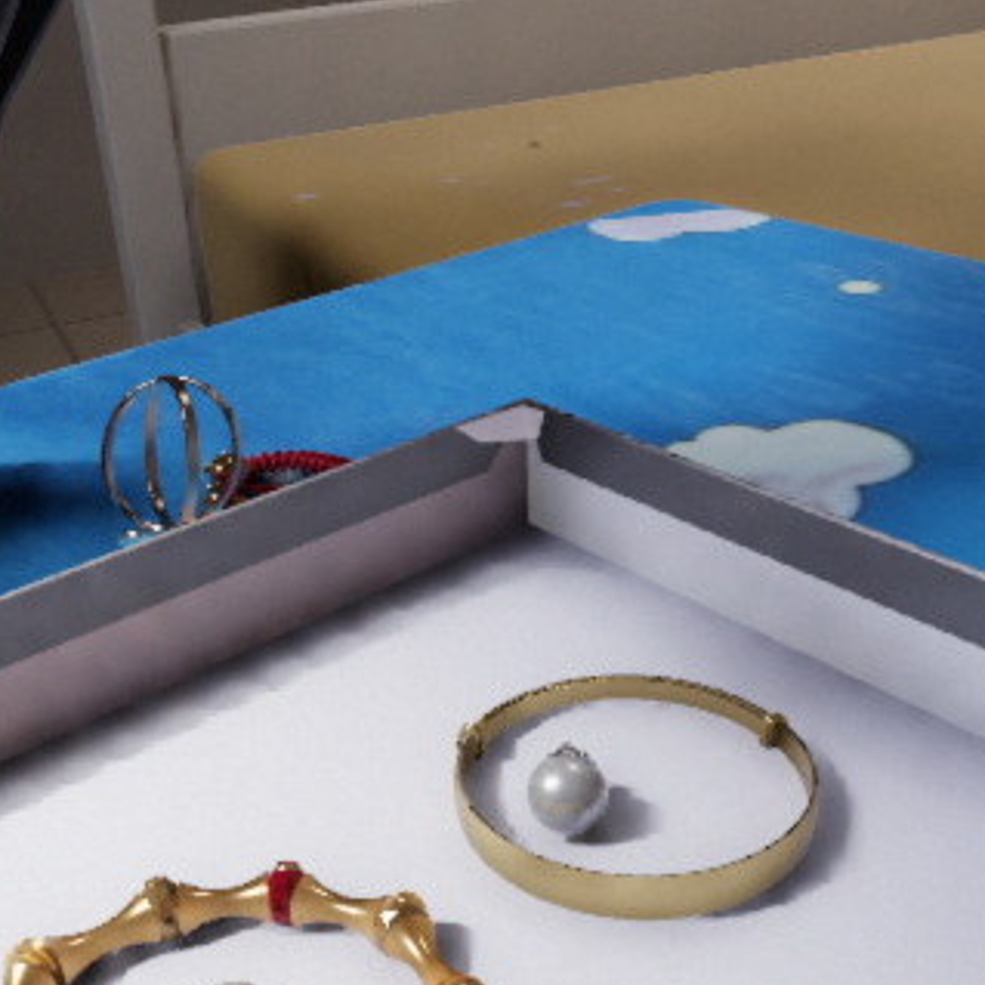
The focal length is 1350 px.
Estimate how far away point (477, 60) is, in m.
1.570
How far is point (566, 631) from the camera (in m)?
0.279
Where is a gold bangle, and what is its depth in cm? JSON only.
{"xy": [708, 896], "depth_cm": 20.5}
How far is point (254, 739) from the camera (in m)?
0.254
